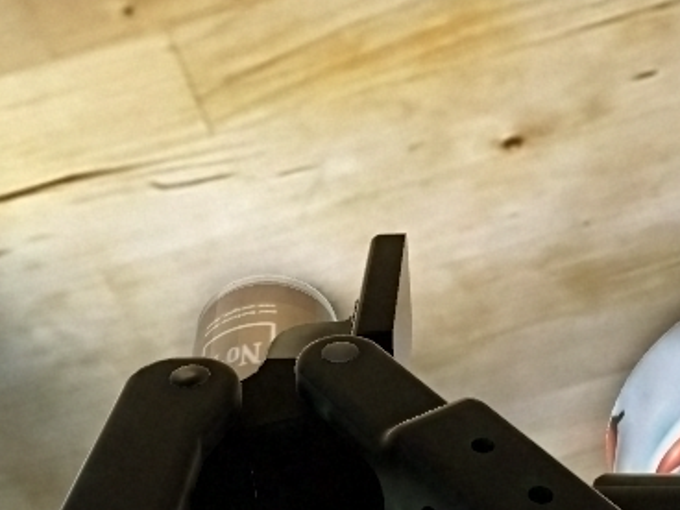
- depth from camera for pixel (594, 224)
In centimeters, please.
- approx. 28.2 cm
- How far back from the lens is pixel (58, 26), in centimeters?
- approx. 24.1 cm
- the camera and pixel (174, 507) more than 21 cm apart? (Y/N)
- N
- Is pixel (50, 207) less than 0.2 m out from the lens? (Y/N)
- N
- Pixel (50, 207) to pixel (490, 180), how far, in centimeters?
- approx. 13.2 cm
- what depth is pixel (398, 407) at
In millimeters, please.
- approx. 105 mm
